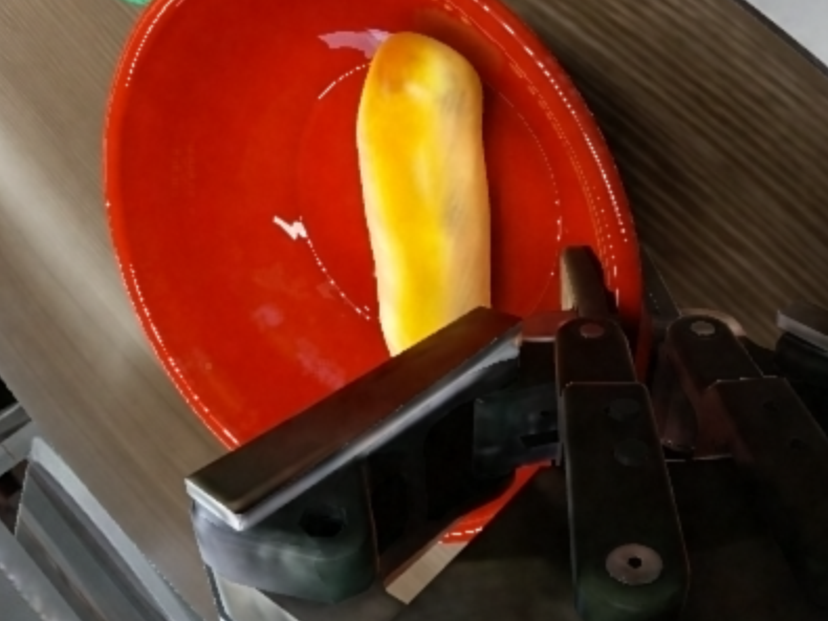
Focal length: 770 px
what in-plane offset gets the end effector aligned with the yellow bread roll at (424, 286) in the wrist cam view
Give it in inches. Answer in a sentence. Answer: To center the yellow bread roll on the tool axis, the gripper moves 1.6 inches left and 0.5 inches down.
How far does the TCP still need to travel forward to reach the level of the yellow bread roll in inches? Answer in a sentence. Answer: The gripper's remaining advance to be level with the yellow bread roll is 0.9 inches.
